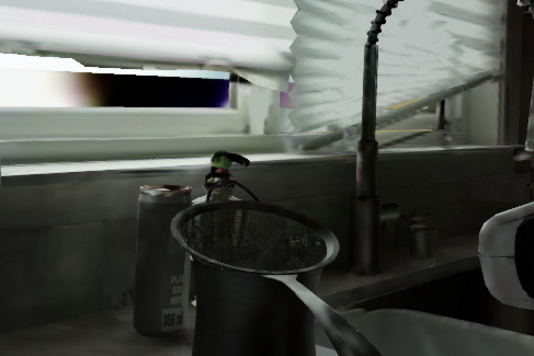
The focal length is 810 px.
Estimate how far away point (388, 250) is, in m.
1.396
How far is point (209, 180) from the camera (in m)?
0.984
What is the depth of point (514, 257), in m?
0.188
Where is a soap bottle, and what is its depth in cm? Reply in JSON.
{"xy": [220, 171], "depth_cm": 98.5}
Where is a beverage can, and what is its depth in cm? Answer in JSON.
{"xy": [168, 285], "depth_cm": 85.1}
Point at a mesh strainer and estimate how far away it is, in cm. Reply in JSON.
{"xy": [342, 334], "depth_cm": 35.0}
